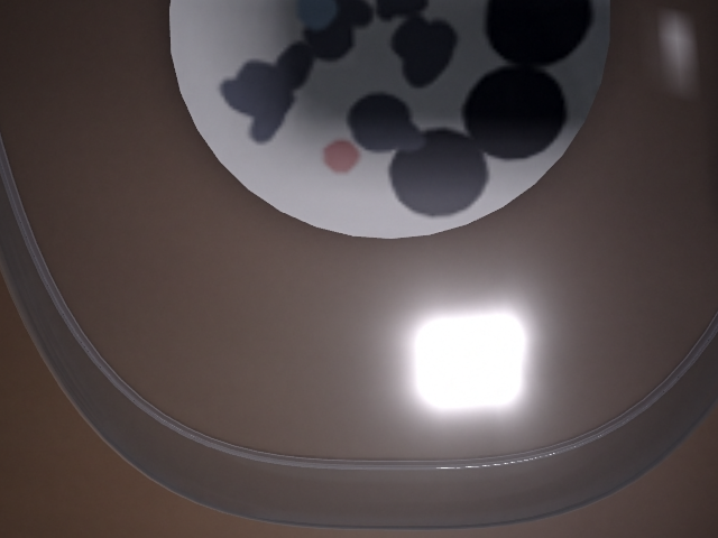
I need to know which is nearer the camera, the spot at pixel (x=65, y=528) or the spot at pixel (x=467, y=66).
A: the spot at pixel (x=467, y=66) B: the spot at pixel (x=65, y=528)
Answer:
A
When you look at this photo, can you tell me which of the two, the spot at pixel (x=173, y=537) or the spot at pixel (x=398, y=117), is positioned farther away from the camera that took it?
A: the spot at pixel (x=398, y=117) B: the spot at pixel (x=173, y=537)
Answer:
B
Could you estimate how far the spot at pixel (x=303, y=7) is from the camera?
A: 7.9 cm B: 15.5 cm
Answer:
A
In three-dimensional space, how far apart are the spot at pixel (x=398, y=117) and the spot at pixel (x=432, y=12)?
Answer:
1.0 cm.
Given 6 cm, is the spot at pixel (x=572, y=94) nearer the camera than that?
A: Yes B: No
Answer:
B
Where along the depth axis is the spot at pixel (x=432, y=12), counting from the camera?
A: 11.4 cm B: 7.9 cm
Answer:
B
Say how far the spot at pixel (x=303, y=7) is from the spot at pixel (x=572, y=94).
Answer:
2.5 cm.
